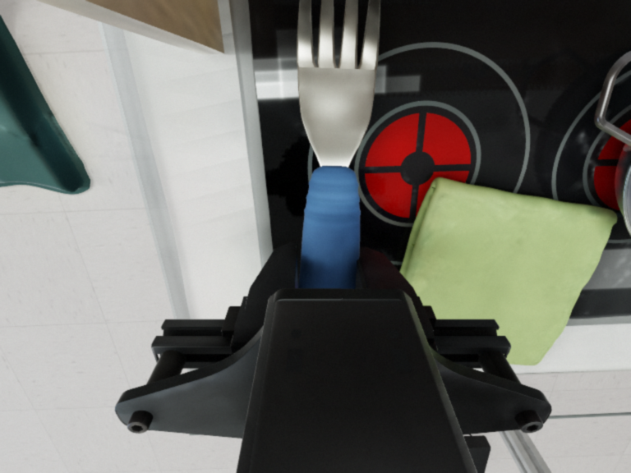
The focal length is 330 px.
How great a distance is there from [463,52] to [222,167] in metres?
0.122

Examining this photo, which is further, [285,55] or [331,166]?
[285,55]

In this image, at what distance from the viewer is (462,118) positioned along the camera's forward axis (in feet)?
0.506

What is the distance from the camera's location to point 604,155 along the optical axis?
162mm

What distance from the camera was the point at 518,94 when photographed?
150 millimetres

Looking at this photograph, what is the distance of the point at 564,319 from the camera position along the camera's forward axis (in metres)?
0.186

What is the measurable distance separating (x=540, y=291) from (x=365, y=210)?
10.4cm

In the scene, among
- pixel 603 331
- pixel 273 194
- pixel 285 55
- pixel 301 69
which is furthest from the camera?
pixel 603 331

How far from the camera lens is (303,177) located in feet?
0.541

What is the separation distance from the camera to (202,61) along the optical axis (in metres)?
0.147

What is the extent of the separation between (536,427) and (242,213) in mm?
146

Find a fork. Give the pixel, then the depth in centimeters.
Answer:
[332,213], 11.1 centimeters

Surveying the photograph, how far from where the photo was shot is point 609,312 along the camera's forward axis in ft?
0.655

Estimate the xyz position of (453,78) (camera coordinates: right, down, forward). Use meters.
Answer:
(0.061, -0.070, 0.147)

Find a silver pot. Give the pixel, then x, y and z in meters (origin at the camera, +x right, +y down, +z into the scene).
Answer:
(621,188), at (0.133, -0.021, 0.145)

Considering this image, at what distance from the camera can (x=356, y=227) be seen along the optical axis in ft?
0.377

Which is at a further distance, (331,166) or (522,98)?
(522,98)

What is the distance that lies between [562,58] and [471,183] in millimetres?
63

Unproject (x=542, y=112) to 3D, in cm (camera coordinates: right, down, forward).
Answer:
(10.5, -5.7, 15.3)
